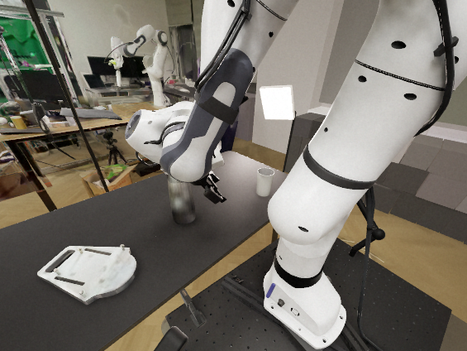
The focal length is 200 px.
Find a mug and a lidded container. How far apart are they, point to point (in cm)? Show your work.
Mug: pixel (269, 173), depth ≈ 99.0 cm
Lidded container: pixel (186, 212), depth ≈ 77.5 cm
Gap across the image ≈ 40.4 cm
Depth gap = 99.0 - 77.5 = 21.5 cm
Total distance = √(gap across the image² + depth gap²) = √(40.4² + 21.5²) = 45.8 cm
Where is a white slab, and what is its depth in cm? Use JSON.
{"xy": [88, 265], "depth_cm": 61.7}
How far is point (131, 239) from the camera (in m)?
0.735
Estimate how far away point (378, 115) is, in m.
0.221
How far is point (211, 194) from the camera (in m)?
0.570
